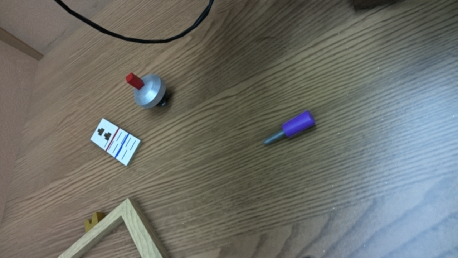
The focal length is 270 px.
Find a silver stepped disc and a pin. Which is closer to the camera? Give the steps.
Silver stepped disc: pixel (149, 98), depth ≈ 32.8 cm
Pin: pixel (292, 128), depth ≈ 24.0 cm
Compare the depths: 24.0 < 32.8
Answer: pin
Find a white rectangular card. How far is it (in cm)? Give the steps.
Location: (118, 139)
Edge pixels: (109, 153), (123, 130)
Span in the image = √((123 - 109)² + (153 - 130)²) = 27 px
Real span ≈ 3.6 cm
Depth = focal length · real span / span in the image = 270 · 3.6 / 27 = 36.0 cm
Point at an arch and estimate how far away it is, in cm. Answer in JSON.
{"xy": [136, 225], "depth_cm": 28.9}
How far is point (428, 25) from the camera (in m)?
0.227
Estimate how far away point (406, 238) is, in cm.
18.3
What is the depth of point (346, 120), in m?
0.232
